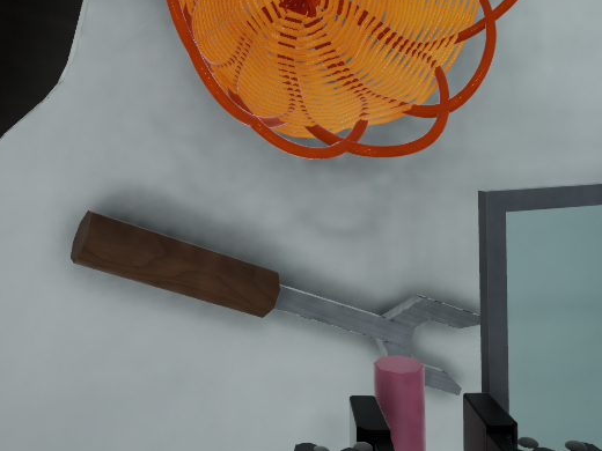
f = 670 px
Along the approach vector, what's the offset from the TCP to the orange basket seen at (x=281, y=97)?
Options: 7.1 cm | 4.3 cm
=> 4.3 cm
Which way is the orange basket seen at (x=281, y=97), left or right of the gripper jaws?
Options: right | left
=> left
the 3d offset from hand to the surface at (x=131, y=226) in hand frame
Options: left by 8.3 cm, up by 4.9 cm and forward by 2.9 cm | right by 8.3 cm, down by 4.9 cm and forward by 2.9 cm | left by 8.3 cm, down by 4.9 cm and forward by 2.9 cm | right by 8.3 cm, up by 4.9 cm and forward by 2.9 cm
=> left by 8.3 cm, up by 4.9 cm and forward by 2.9 cm
Would the hand remain short of the surface at (x=361, y=256) following a 10 cm forward move along its axis?
Options: No | Yes
=> No
From the wrist camera view, how far is the surface at (x=428, y=160) from the fingertips?
Options: 4.9 cm | 7.4 cm | 11.0 cm
=> 11.0 cm
What's the planar correction from the current tool axis to the surface at (x=361, y=256)?
Options: left by 0.4 cm and up by 3.0 cm | left by 0.4 cm and down by 3.0 cm
=> left by 0.4 cm and up by 3.0 cm
Teleop check: in the wrist view, should I jog up or down to line up with the orange basket seen at (x=281, y=97), and how far?
Options: down by 9.0 cm | up by 9.0 cm
=> up by 9.0 cm
